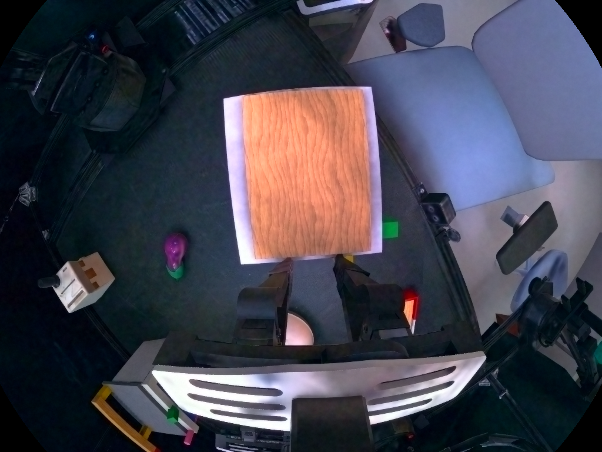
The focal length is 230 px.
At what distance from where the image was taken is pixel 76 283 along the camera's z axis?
10.39 inches

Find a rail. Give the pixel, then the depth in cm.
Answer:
[129,429], 23.7 cm

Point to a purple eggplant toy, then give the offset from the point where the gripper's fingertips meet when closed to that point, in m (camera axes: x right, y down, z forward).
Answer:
[179,245], offset (-0.198, 0.002, 0.142)

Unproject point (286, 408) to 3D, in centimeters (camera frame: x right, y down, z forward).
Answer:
(-0.6, 7.6, 7.8)

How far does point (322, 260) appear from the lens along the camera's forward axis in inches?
14.36

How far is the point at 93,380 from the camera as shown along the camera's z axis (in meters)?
0.292

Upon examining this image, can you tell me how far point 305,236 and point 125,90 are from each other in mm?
335

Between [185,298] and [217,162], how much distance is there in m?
0.249

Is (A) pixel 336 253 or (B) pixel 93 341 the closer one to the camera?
(A) pixel 336 253

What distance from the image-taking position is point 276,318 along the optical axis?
0.108 m

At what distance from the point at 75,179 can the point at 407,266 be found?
66.2 centimetres

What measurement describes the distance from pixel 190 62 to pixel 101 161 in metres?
0.251

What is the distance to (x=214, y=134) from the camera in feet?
1.058

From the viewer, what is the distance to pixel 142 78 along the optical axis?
25.9 centimetres

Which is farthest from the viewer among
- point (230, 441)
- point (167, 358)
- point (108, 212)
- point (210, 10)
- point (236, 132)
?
point (108, 212)

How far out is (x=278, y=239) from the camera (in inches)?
6.83

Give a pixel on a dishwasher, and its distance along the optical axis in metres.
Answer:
[138, 377], 0.278 metres

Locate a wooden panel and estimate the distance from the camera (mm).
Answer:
[293, 150], 160 mm

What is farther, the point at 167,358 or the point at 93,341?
the point at 93,341

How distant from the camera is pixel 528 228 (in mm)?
403

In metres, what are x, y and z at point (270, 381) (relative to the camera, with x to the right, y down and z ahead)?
(-0.011, 0.054, 0.069)
